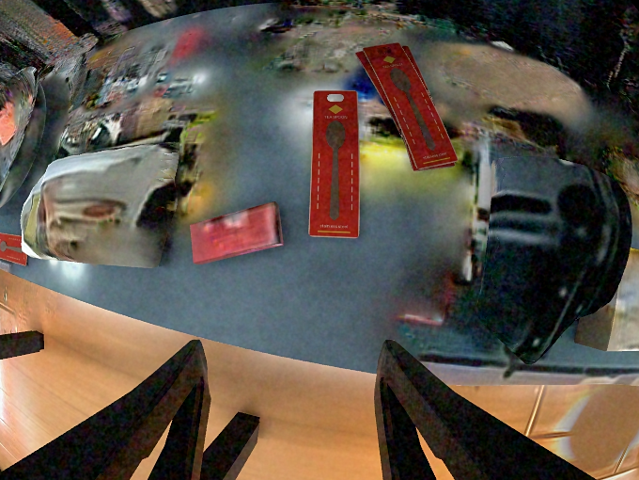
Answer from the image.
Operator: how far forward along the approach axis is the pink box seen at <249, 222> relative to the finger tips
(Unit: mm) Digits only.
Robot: 167
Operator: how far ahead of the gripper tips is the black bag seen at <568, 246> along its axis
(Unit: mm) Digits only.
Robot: 53
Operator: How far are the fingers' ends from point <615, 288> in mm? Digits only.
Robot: 295
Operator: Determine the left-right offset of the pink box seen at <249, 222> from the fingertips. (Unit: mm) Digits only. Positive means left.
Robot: 33
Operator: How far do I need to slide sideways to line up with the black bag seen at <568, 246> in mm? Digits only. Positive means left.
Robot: -176
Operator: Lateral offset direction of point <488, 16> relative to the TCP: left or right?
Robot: right
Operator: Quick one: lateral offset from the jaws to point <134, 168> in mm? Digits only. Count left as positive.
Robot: 156
